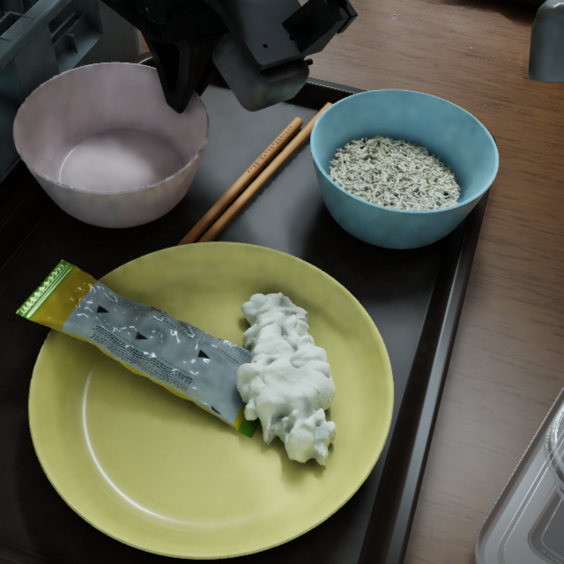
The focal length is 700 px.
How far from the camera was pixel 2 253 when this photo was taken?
44.1cm

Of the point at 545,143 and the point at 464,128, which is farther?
the point at 545,143

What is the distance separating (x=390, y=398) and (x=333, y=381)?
44 mm

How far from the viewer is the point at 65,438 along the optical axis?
14.02 inches

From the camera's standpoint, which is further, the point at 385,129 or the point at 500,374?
the point at 385,129

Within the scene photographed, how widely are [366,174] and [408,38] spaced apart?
21.9 centimetres

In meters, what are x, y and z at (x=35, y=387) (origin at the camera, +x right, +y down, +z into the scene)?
(-0.124, 0.053, 0.353)

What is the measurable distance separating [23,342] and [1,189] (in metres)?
0.14

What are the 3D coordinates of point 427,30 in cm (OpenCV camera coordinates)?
(13.3, -22.9, 63.8)

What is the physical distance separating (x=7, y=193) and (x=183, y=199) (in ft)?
0.41

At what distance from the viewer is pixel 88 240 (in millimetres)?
458

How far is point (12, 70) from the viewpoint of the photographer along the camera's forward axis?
1.438 ft

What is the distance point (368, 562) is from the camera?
12.99 inches

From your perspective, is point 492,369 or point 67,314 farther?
point 492,369

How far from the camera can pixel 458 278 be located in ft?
1.40

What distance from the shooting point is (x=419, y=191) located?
0.47 m

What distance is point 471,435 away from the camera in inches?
15.08
